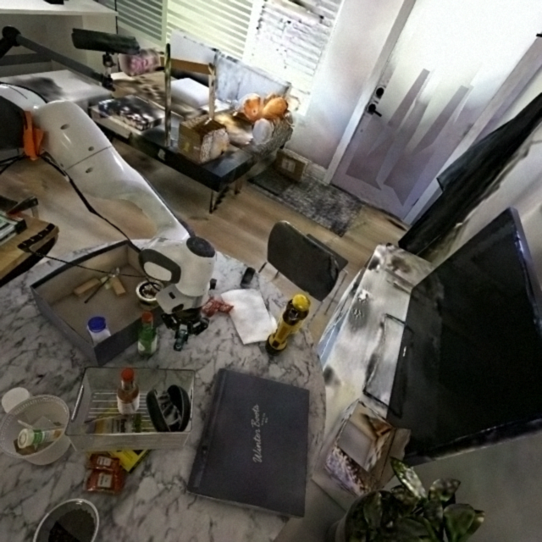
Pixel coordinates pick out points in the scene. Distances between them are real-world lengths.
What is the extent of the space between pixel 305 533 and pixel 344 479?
182 millimetres

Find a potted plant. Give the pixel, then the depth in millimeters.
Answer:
[363, 519], 683 millimeters

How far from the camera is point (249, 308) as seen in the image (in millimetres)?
1127

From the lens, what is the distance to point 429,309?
4.290ft

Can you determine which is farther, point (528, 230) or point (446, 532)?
point (528, 230)

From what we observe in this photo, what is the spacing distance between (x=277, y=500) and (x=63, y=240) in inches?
79.35

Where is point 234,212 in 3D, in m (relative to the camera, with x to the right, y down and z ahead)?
(-0.326, -0.521, 2.748)

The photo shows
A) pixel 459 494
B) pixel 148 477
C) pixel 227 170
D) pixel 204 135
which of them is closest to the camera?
pixel 148 477

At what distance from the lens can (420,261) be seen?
1886 millimetres

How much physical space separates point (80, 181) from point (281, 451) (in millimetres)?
792

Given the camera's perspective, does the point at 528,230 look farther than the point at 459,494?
Yes

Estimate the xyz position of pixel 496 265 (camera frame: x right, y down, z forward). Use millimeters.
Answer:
(769, -19, 1058)

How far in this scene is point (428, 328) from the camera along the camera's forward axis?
4.010ft

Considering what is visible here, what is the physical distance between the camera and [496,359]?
796mm

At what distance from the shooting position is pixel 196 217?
8.383 ft

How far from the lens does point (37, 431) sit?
0.641 metres

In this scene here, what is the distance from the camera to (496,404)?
0.712 metres

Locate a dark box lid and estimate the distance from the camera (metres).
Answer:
[265, 447], 0.809 metres

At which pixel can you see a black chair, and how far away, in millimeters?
(313,267), 1514 millimeters

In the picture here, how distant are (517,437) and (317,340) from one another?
142.3cm
